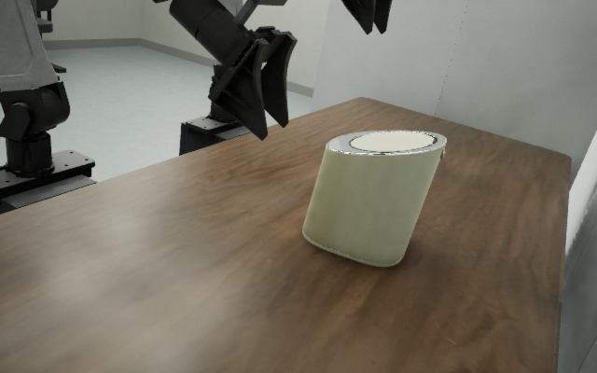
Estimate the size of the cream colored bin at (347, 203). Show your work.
True size ≈ 17.1 cm
Edges: (350, 255), (391, 130)
Apparent size = sqrt((391 - 350)^2 + (255 - 130)^2) = 132 px
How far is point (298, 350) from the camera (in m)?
0.430
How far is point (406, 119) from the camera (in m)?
1.276
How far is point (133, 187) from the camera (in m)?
0.662
